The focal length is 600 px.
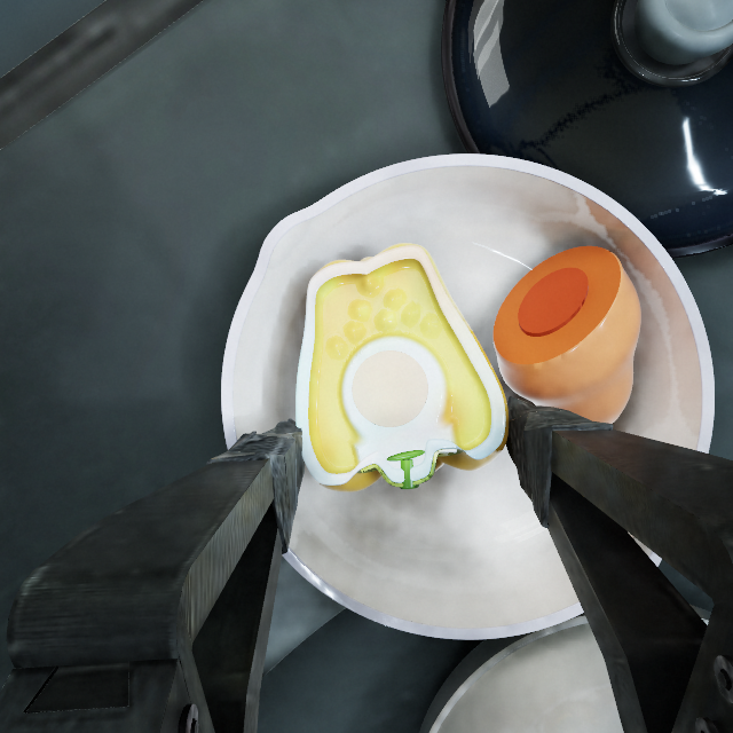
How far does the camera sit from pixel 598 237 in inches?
5.90

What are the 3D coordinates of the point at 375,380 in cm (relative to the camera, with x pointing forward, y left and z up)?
(13.9, -0.2, -0.3)

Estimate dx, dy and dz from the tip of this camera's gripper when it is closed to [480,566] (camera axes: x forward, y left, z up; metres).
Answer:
(0.019, -0.023, -0.042)

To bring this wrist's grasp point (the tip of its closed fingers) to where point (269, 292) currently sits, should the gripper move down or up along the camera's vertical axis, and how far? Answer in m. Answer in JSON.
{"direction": "up", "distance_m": 0.032}

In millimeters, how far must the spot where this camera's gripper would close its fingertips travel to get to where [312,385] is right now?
24

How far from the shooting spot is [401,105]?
0.169 m

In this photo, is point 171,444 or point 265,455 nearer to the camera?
point 265,455

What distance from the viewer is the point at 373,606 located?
149mm

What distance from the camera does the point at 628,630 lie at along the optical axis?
0.103 m

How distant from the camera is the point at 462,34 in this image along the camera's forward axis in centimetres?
15.8

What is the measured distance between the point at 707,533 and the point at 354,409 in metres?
0.081

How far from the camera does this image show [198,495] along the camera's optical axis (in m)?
0.097

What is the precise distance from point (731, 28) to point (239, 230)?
0.430ft

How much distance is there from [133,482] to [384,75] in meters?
0.141

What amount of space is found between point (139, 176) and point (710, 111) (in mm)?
156

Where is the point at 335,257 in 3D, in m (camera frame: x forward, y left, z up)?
(0.163, 0.009, 0.030)

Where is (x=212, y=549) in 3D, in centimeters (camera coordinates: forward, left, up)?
(8.1, 2.1, -2.5)

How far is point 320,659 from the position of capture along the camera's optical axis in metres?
0.181

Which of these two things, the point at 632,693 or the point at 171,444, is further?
the point at 171,444

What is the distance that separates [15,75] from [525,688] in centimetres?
22.1

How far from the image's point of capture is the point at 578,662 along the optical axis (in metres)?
0.148

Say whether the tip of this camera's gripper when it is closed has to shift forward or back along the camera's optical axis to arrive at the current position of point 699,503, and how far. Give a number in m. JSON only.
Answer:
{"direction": "back", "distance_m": 0.068}

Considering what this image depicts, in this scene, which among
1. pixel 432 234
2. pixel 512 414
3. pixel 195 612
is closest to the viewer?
pixel 195 612

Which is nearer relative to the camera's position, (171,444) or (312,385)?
(312,385)

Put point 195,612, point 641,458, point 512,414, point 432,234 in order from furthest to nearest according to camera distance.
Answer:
point 432,234 > point 512,414 > point 641,458 > point 195,612

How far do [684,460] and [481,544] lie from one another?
8.4cm

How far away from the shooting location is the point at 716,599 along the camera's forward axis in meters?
0.073
